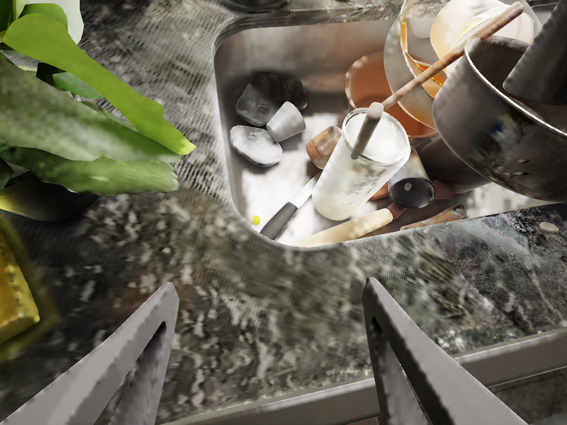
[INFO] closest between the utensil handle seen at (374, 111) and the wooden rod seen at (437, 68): utensil handle
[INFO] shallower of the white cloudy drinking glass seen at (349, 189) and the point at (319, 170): white cloudy drinking glass seen at (349, 189)
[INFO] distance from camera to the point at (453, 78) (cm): 29
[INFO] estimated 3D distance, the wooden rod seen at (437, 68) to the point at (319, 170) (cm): 18
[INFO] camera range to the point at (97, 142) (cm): 14
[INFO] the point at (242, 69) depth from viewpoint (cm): 44
